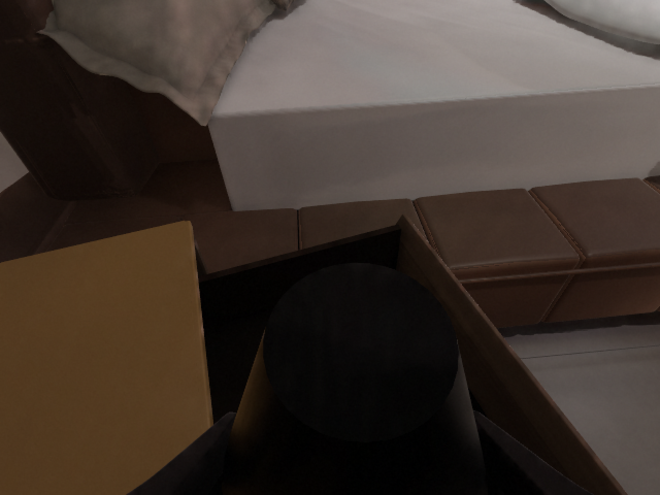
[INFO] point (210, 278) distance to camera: 42.6 centimetres
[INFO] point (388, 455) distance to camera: 3.8 centimetres
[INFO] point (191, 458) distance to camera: 7.7 centimetres
